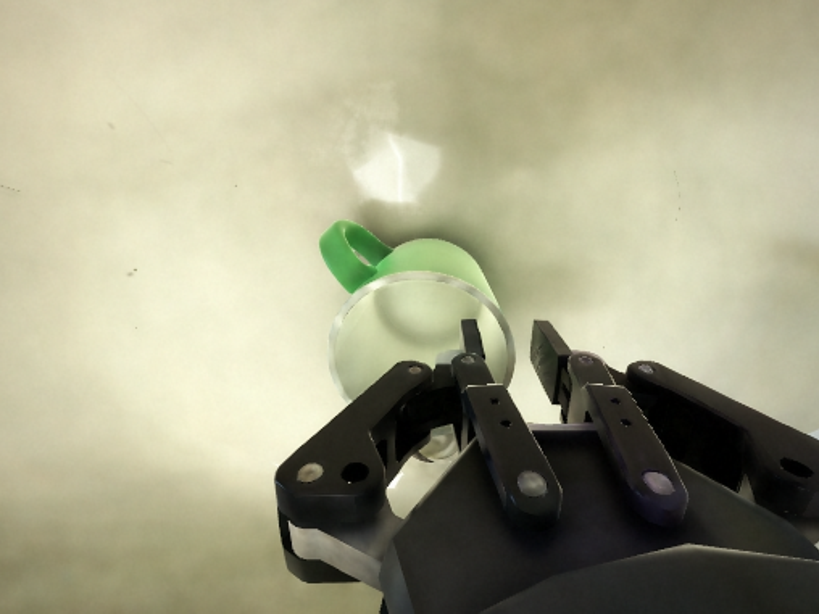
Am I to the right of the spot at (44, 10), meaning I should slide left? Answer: yep
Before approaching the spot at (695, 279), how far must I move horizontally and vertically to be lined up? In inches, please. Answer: right: 4.6 and up: 0.6
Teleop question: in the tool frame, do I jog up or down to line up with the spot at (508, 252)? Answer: up
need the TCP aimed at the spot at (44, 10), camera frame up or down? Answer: up
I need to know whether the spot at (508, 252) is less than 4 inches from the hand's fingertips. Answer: yep
